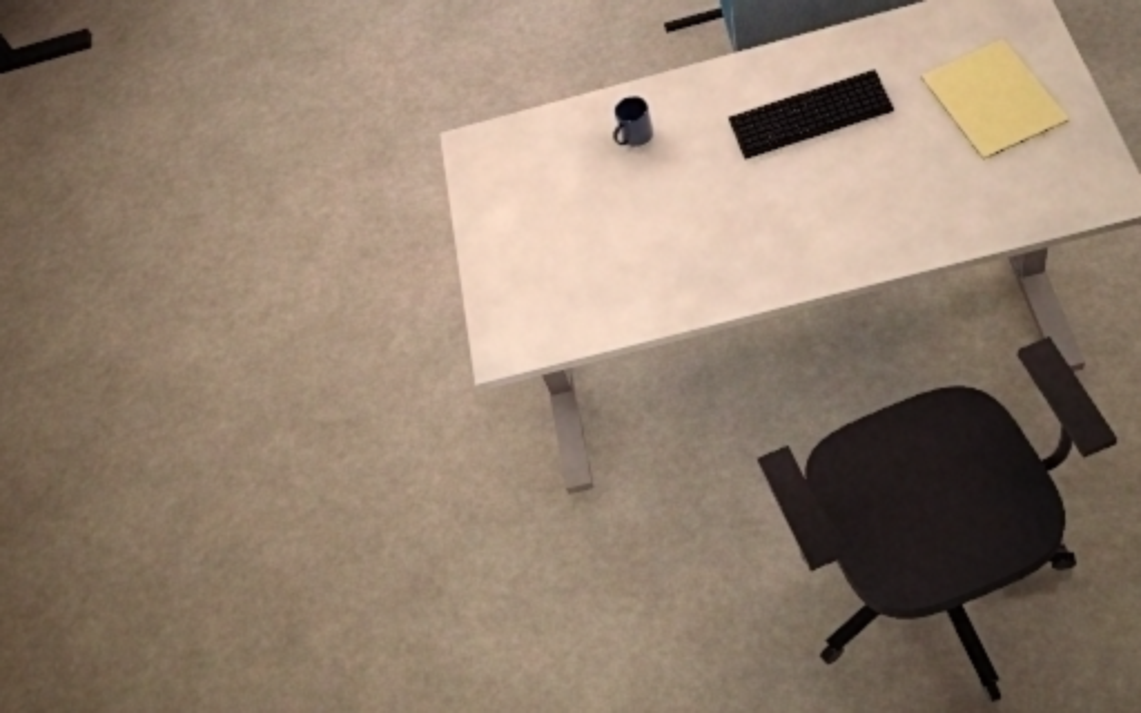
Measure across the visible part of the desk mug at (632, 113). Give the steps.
True size ~ 11.7 cm
Opposite edges: (632, 96), (632, 146)
Apparent size = 146 - 96 = 50 px
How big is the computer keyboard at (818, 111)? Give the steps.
True size ~ 35.7 cm
Opposite edges: (735, 138), (884, 90)
Apparent size = sqrt((884 - 735)**2 + (138 - 90)**2) = 157 px
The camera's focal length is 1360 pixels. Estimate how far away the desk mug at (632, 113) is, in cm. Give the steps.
Distance from the camera = focal length * true size / apparent size = 1360 * 11.7 / 50 = 318.2 cm
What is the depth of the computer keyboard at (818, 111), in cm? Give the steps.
Distance from the camera = focal length * true size / apparent size = 1360 * 35.7 / 157 = 309.2 cm
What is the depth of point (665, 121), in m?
3.27
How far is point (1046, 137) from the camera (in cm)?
301.1
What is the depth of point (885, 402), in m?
3.56
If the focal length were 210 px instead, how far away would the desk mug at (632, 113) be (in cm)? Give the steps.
Distance from the camera = focal length * true size / apparent size = 210 * 11.7 / 50 = 49.1 cm
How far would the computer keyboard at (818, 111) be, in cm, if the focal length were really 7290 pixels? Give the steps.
Distance from the camera = focal length * true size / apparent size = 7290 * 35.7 / 157 = 1657.7 cm
